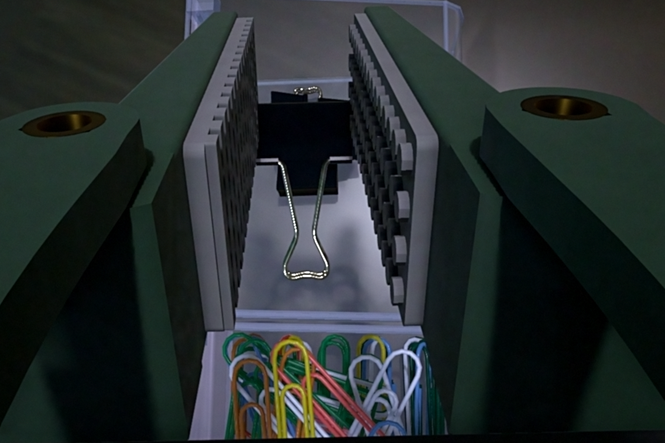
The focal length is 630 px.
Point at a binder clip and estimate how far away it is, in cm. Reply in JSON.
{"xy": [306, 126], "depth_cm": 12.0}
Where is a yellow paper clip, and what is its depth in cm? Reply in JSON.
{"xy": [274, 363], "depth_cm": 16.9}
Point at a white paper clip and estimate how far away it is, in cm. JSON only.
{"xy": [386, 361], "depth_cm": 16.9}
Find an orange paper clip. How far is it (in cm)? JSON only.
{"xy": [257, 362], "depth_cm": 17.0}
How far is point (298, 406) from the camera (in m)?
0.17
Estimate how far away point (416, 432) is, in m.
0.18
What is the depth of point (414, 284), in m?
0.07
